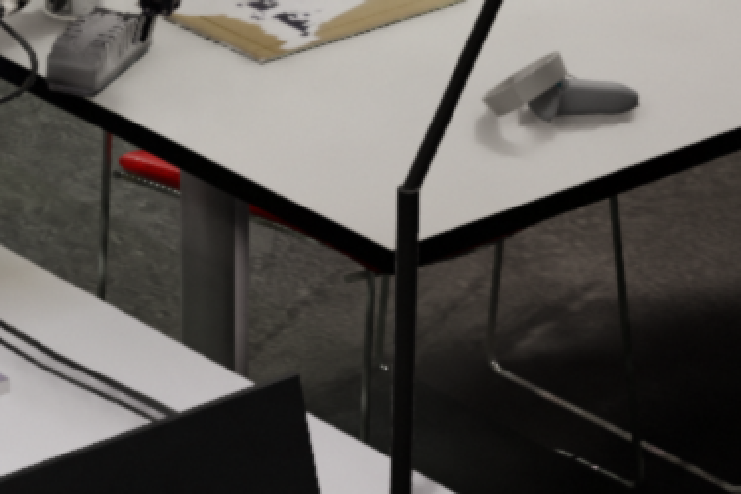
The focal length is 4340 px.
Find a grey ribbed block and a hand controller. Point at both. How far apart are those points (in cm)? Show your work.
Grey ribbed block: at (101, 48), depth ≈ 438.1 cm
Hand controller: at (548, 103), depth ≈ 430.4 cm
Difference in the image plane ≈ 44.7 cm
Depth difference = 438.1 - 430.4 = 7.7 cm
Distance = √(difference in the image plane² + depth difference²) = √(44.7² + 7.7²) = 45.4 cm
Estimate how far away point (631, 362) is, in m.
5.08
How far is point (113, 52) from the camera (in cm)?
440.4
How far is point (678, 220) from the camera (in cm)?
584.6
